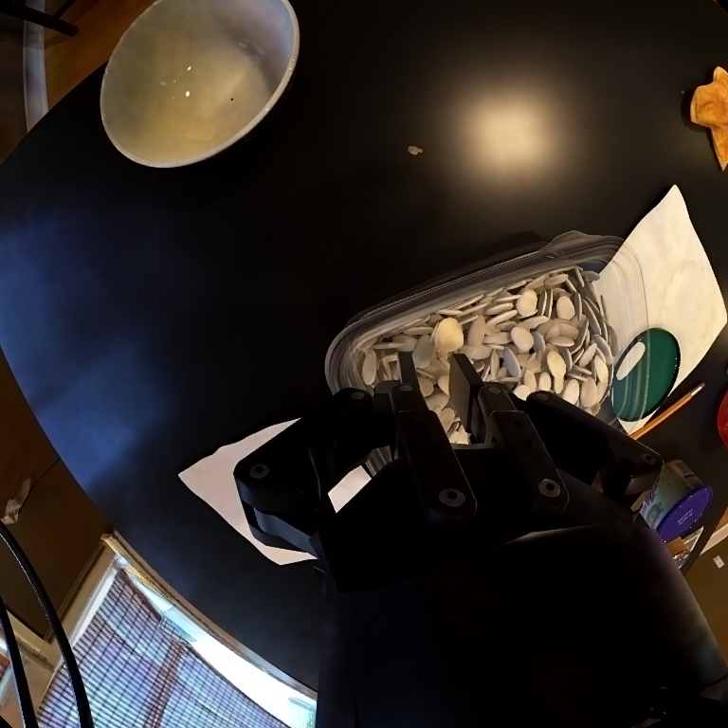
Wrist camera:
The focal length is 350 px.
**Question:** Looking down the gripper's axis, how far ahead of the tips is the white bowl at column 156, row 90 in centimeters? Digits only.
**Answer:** 3.9

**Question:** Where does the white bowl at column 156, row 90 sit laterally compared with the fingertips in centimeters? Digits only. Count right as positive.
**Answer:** -16.3

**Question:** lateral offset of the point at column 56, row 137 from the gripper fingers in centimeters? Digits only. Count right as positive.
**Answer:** -29.5

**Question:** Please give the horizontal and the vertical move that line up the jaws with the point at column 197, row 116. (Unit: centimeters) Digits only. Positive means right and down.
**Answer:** (-14.2, -15.0)

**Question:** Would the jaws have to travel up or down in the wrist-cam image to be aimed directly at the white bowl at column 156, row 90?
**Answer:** up

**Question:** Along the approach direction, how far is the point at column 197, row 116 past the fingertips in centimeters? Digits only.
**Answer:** 5.6

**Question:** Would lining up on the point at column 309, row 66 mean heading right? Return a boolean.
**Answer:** False

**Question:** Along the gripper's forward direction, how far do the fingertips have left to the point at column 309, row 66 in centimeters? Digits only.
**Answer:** 6.7

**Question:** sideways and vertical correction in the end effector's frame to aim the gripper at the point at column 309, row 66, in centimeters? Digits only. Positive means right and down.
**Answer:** (-7.0, -17.7)

